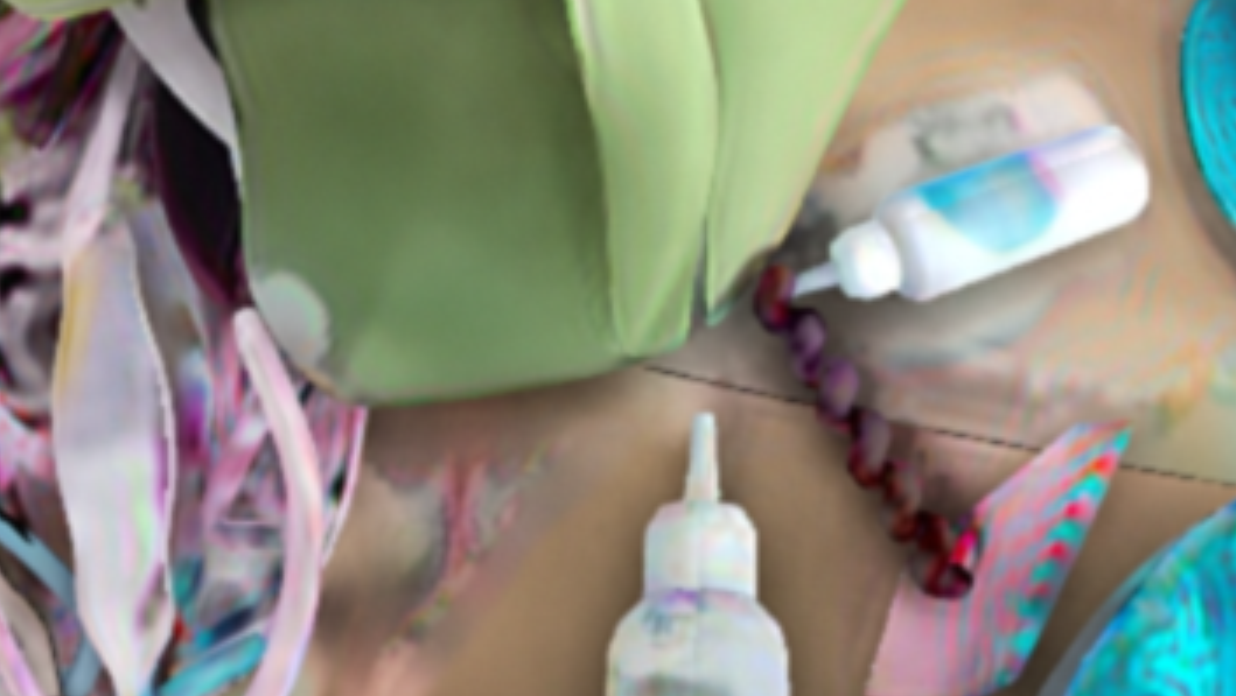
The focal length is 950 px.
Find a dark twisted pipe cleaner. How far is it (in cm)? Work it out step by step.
Location: (768, 306)
Opposite edges: (764, 273), (959, 598)
Size in the image = √((959 - 764)² + (598 - 273)²) = 379 px
Physical size ≈ 7.3 cm
Depth = focal length · physical size / size in the image = 950 · 7.3 / 379 = 18.3 cm
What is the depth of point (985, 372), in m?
0.201
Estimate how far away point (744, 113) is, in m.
0.146
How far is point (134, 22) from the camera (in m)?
0.166
